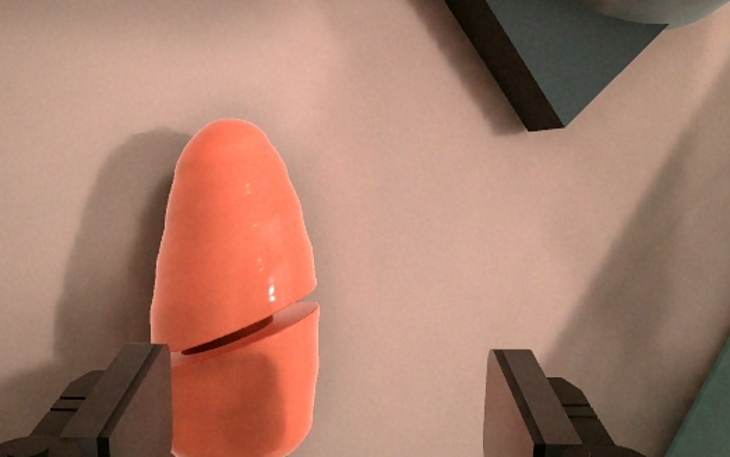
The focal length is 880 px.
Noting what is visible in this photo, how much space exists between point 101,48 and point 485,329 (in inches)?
5.04

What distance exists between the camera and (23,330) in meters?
0.197

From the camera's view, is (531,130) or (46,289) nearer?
(46,289)

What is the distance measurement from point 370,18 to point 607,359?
128 millimetres

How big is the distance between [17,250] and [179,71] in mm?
55

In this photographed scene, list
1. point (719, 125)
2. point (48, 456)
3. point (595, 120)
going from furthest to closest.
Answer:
point (719, 125), point (595, 120), point (48, 456)

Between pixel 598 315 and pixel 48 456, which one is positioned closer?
pixel 48 456

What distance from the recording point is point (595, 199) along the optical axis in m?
0.270

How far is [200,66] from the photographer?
21.3 cm

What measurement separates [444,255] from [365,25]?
0.066m

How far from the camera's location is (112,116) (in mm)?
204

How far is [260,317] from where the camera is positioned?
0.590 feet

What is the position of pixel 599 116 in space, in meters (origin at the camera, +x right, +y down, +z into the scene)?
(0.072, -0.034, 0.270)

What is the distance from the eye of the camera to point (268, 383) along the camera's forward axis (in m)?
0.180

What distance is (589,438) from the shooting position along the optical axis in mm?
128

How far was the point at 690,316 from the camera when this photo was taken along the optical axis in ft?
0.951

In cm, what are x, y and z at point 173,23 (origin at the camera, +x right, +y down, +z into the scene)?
(-4.5, -4.9, 21.0)

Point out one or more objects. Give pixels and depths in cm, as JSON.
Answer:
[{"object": "orange carrot", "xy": [236, 252], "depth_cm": 18.1}]
